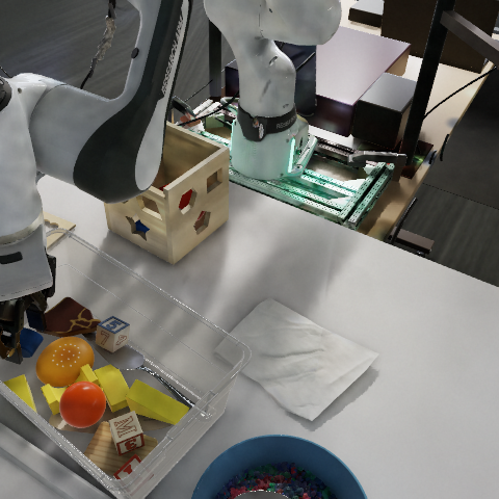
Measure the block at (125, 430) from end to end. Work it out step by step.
Real size ≈ 4.0 cm
Edge pixels: (120, 415), (133, 450)
Size in the image = sqrt((133 - 120)^2 + (450 - 415)^2) = 37 px
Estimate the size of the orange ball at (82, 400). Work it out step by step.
Real size ≈ 5.0 cm
Edge pixels: (82, 381), (82, 428)
Size in the image = 428 - 381 = 47 px
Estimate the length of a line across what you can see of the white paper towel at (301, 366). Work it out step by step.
Real size ≈ 16.8 cm
Edge pixels: (232, 330), (346, 389)
Size in the image = sqrt((346 - 232)^2 + (389 - 330)^2) = 128 px
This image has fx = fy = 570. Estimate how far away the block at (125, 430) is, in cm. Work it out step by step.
Distance from the camera = focal length * real size / size in the image = 570 * 4.0 / 37 = 61.6 cm
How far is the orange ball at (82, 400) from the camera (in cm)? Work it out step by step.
Distance from the camera = focal length * real size / size in the image = 570 * 5.0 / 47 = 60.6 cm
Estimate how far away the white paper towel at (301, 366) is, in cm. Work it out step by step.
Distance from the camera = focal length * real size / size in the image = 570 * 16.8 / 128 = 74.8 cm
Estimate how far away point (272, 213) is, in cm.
97.1
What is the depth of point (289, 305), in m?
0.818
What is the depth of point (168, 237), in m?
0.831
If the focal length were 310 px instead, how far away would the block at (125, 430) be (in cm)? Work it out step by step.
Distance from the camera = focal length * real size / size in the image = 310 * 4.0 / 37 = 33.5 cm
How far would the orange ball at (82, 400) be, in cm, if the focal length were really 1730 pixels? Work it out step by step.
Distance from the camera = focal length * real size / size in the image = 1730 * 5.0 / 47 = 184.0 cm
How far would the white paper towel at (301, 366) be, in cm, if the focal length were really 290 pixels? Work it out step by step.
Distance from the camera = focal length * real size / size in the image = 290 * 16.8 / 128 = 38.1 cm
